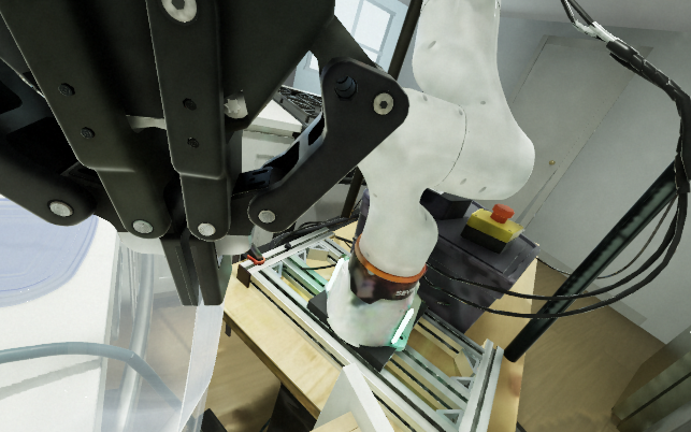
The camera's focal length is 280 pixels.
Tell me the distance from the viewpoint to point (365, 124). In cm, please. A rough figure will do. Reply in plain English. Judging by eye, point (365, 124) is 7 cm from the camera.
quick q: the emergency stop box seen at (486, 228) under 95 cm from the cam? Yes.
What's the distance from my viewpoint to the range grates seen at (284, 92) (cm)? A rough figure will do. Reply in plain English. From the viewpoint of this photo, the range grates seen at (284, 92) are 140 cm away.
